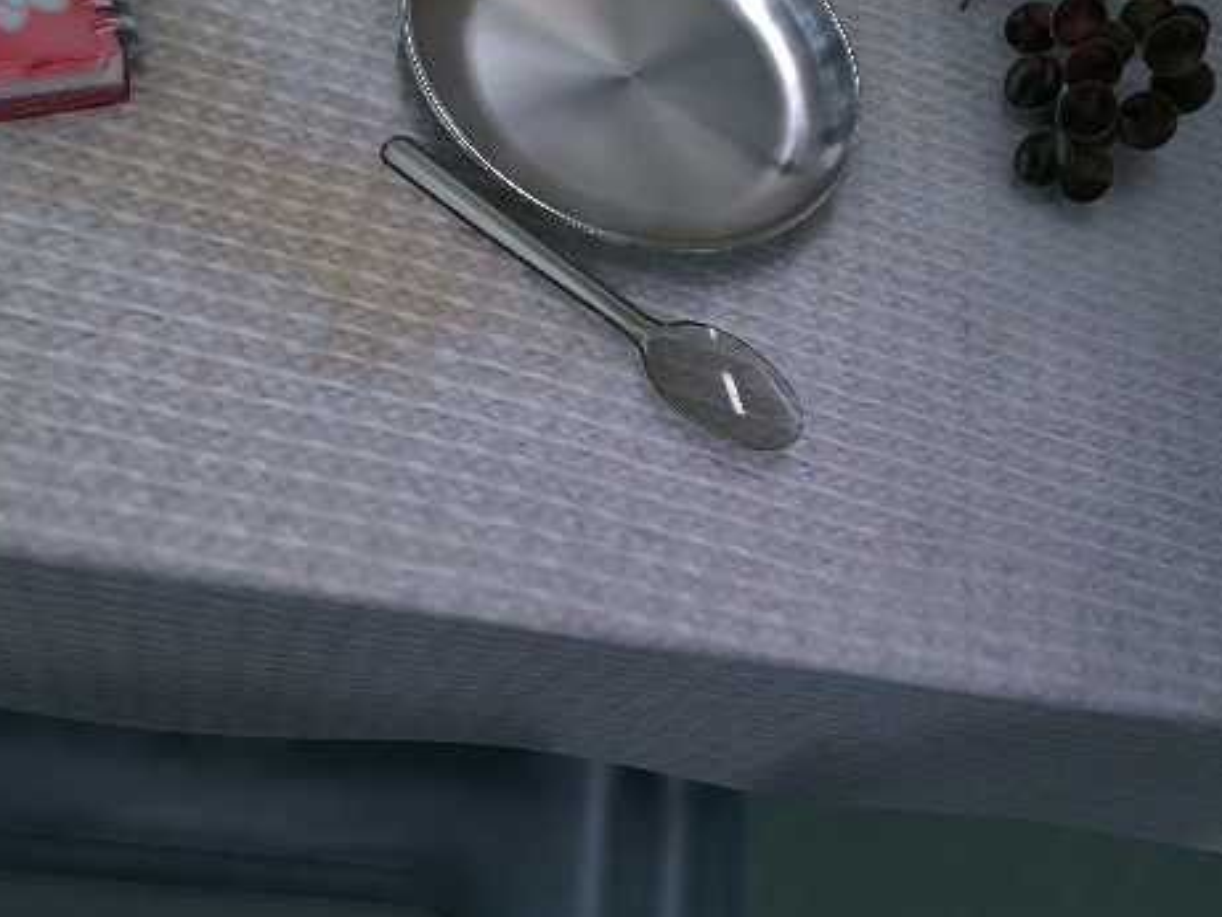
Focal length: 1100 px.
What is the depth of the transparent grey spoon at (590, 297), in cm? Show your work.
Real span ≈ 13.2 cm
Edges: (381, 158), (800, 437)
Span in the image = √((800 − 381)² + (437 − 158)²) = 503 px
Depth = focal length × real span / span in the image = 1100 × 13.2 / 503 = 28.9 cm
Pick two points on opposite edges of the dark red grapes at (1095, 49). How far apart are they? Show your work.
Real span ≈ 6.6 cm
Edges: (1005, 76), (1208, 16)
Span in the image = √((1208 − 1005)² + (76 − 16)²) = 212 px
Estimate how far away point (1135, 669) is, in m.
0.297
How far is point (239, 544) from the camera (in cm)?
24.3
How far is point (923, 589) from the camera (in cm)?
28.8
